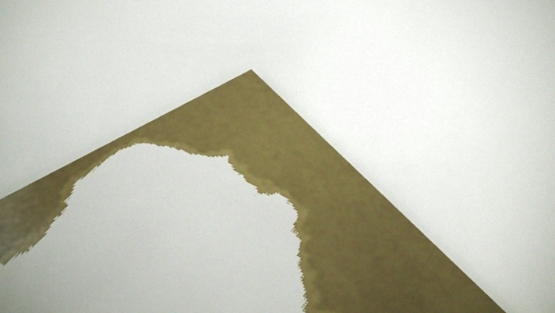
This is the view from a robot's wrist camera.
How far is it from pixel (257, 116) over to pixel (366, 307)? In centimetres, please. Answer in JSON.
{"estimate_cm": 8.2}

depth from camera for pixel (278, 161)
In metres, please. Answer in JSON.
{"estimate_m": 0.231}

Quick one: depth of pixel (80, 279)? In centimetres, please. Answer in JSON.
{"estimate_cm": 20.5}

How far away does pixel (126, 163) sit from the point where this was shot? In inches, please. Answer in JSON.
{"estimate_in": 9.2}

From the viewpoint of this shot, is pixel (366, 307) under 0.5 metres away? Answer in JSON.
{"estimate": true}

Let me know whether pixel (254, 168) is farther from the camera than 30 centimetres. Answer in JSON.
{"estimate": false}

